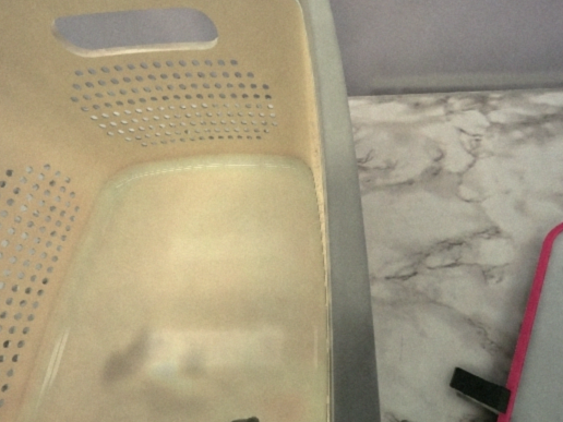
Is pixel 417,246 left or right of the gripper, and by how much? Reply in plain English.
Just about 9.2 cm right.
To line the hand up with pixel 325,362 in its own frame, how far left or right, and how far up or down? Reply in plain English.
Shift 0.1 cm right and 8.8 cm down.
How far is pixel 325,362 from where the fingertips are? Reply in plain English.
My estimate: 15.4 cm.
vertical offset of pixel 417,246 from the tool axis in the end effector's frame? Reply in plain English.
Go 1.0 cm down.
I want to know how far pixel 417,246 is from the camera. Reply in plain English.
Roughly 27.2 cm from the viewpoint.
